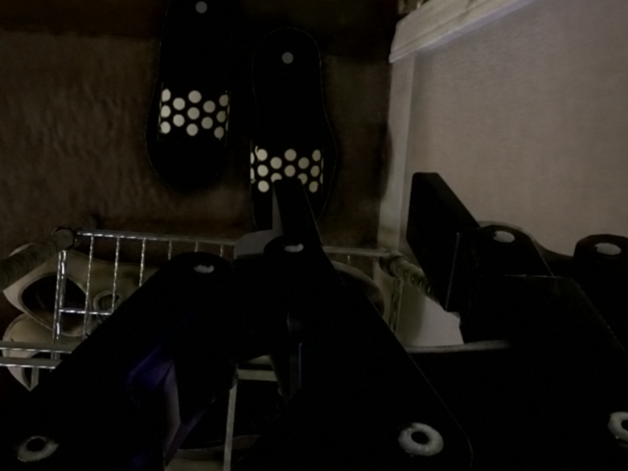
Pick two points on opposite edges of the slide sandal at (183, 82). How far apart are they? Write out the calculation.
True size ≈ 9.1 cm
Edge pixels: (156, 80), (224, 86)
Apparent size = √((224 - 156)² + (86 - 80)²) = 68 px
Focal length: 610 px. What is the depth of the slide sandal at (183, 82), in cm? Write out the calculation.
Distance = focal length · true size / apparent size = 610 · 9.1 / 68 = 81.6 cm
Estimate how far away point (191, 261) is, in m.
0.121
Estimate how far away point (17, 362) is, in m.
0.278
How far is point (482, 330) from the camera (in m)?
0.118
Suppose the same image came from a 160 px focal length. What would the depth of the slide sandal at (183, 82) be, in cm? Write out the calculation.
Distance = focal length · true size / apparent size = 160 · 9.1 / 68 = 21.4 cm
